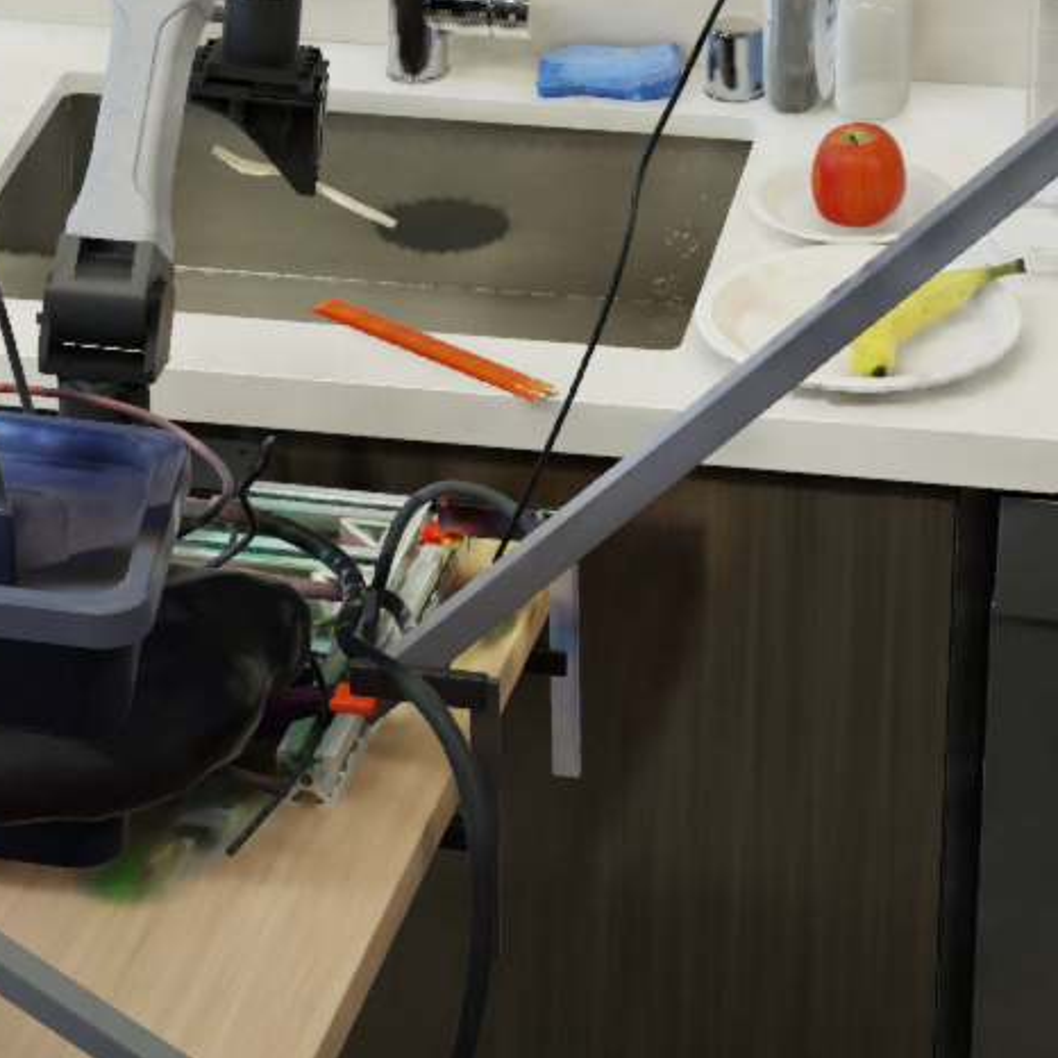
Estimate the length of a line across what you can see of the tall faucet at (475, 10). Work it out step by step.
Actual size ≈ 11.7 cm
Opposite edges: (388, 9), (537, 12)
Size in the image = sqrt((537 - 388)^2 + (12 - 9)^2) = 149 px
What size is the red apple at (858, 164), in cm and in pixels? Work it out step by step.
Actual size ≈ 8.1 cm
Opposite edges: (858, 122), (858, 229)
Size in the image = 229 - 122 = 107 px
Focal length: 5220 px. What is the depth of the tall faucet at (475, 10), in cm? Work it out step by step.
Distance = focal length * actual size / size in the image = 5220 * 11.7 / 149 = 409.9 cm
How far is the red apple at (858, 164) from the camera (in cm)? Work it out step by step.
Distance = focal length * actual size / size in the image = 5220 * 8.1 / 107 = 395.2 cm
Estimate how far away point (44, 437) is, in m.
3.23
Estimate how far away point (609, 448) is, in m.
3.62
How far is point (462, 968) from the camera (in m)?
3.86
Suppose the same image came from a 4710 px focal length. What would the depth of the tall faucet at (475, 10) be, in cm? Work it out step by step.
Distance = focal length * actual size / size in the image = 4710 * 11.7 / 149 = 369.8 cm
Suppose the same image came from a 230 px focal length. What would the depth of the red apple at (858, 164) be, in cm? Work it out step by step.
Distance = focal length * actual size / size in the image = 230 * 8.1 / 107 = 17.4 cm
